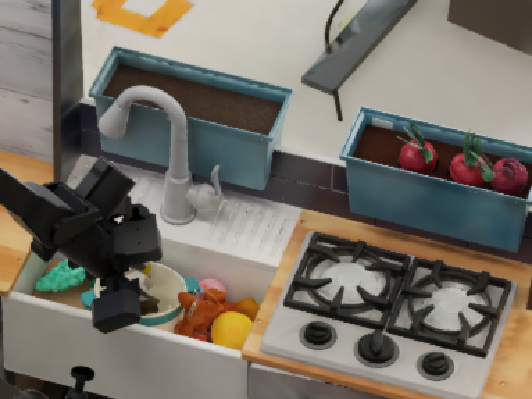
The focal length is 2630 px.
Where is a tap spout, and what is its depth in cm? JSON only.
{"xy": [117, 116], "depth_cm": 347.7}
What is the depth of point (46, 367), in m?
3.553
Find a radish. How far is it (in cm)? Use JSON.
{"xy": [418, 149], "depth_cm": 345.3}
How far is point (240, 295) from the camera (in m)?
3.587
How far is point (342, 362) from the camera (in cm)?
339.1
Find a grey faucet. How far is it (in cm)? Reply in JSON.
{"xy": [174, 210], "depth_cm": 355.5}
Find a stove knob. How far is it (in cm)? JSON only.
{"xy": [321, 334], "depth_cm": 340.4}
